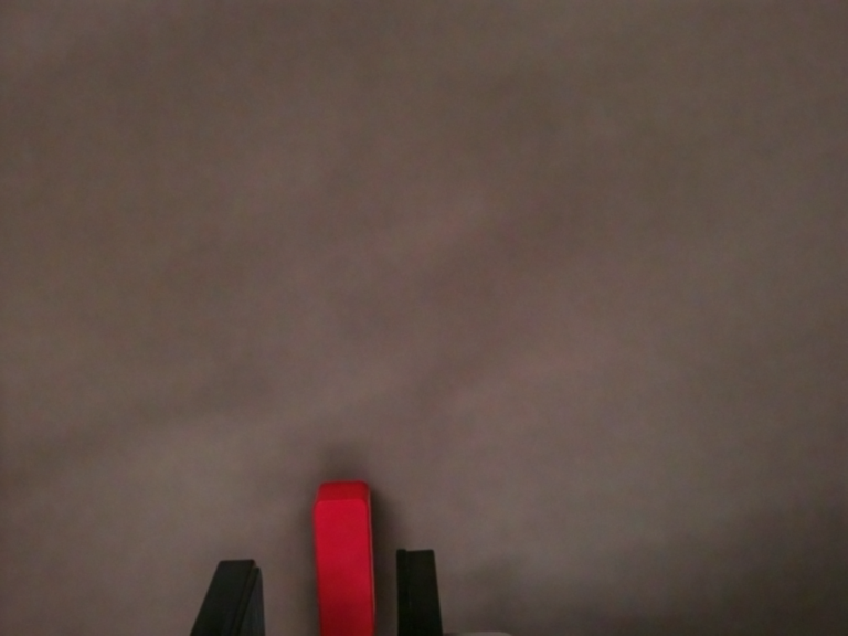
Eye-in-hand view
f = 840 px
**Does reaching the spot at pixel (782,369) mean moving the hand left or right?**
Right

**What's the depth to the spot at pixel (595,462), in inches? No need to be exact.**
7in

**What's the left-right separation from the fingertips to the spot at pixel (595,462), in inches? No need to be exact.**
Right 2in

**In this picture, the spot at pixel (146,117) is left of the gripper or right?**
Left

